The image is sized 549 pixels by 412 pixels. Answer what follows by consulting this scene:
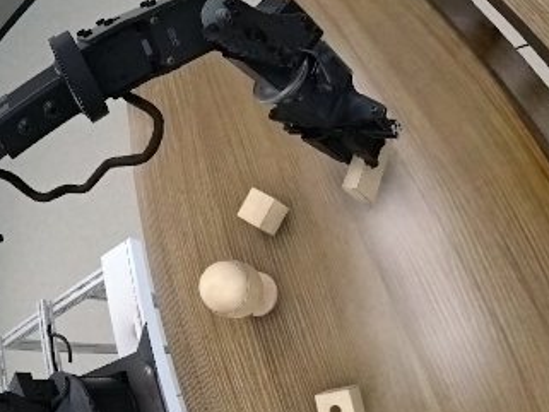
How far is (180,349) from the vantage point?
0.383m

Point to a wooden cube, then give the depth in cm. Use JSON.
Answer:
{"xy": [262, 206], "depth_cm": 35.3}

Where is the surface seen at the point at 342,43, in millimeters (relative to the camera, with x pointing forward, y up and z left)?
(407, 181, -72)

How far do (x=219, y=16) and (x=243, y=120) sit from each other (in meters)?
0.258

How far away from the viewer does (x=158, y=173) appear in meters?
0.471

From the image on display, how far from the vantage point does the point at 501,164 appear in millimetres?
295

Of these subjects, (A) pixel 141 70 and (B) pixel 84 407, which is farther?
(B) pixel 84 407

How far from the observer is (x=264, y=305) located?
347mm

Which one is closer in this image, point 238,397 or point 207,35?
point 207,35

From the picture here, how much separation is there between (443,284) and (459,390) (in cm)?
8.7

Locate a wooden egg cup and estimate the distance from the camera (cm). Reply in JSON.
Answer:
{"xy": [255, 281], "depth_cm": 31.3}

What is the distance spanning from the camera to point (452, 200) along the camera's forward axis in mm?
307

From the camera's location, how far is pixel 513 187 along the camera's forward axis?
0.286m

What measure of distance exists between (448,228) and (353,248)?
84 mm

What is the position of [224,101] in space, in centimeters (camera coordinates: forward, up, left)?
(45.6, 12.4, 6.0)

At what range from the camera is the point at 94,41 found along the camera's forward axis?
0.157 m

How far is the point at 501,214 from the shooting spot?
0.933ft

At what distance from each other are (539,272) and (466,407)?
0.122 m

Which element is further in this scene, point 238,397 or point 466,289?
point 238,397
